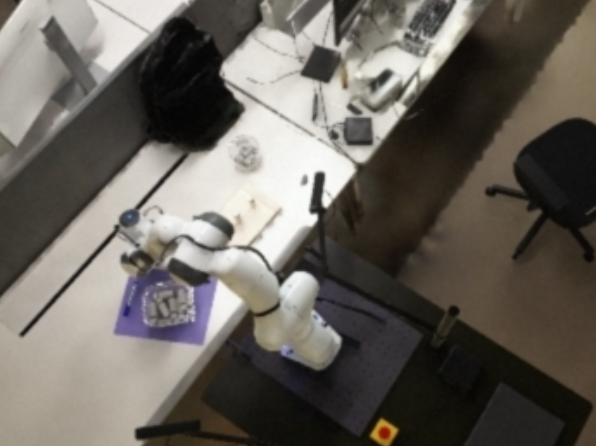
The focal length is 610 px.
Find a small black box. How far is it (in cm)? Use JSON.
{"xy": [451, 370], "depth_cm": 209.8}
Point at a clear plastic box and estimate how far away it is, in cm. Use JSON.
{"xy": [164, 305], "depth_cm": 217.4}
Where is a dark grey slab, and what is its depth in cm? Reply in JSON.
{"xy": [520, 434], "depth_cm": 205.1}
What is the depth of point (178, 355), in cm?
217.6
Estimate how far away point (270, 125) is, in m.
2.539
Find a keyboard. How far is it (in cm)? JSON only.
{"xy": [420, 45], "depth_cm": 268.4}
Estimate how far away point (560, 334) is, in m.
2.958
